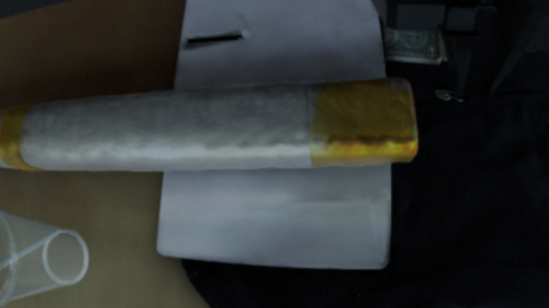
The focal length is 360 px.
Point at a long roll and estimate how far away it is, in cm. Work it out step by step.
Location: (7, 141)
Edge pixels: (134, 94), (137, 171)
Span in pixels = sqrt((137 - 134)^2 + (171 - 94)^2) = 77 px
True span ≈ 6.6 cm
Depth = focal length * true span / span in pixels = 360 * 6.6 / 77 = 30.9 cm
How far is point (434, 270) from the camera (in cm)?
23.9
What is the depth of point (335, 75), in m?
0.31
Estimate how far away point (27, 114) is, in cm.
31.2
